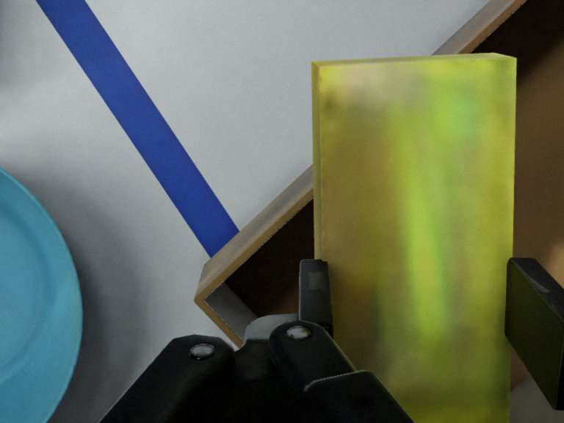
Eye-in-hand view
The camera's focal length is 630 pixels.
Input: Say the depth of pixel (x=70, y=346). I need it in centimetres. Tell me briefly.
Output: The distance between the lens and pixel (x=70, y=346) is 31.7 centimetres.
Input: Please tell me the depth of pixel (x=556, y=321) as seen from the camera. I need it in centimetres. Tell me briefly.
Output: Seen from the camera, pixel (x=556, y=321) lies at a depth of 13.4 centimetres.
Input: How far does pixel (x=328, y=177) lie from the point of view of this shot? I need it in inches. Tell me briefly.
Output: Seen from the camera, pixel (x=328, y=177) lies at a depth of 6.4 inches.
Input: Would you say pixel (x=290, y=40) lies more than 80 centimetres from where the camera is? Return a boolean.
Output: False
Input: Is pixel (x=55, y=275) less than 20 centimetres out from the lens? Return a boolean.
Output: False
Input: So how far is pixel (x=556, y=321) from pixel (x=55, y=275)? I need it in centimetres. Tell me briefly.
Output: The Euclidean distance from pixel (x=556, y=321) to pixel (x=55, y=275) measures 28.3 centimetres.
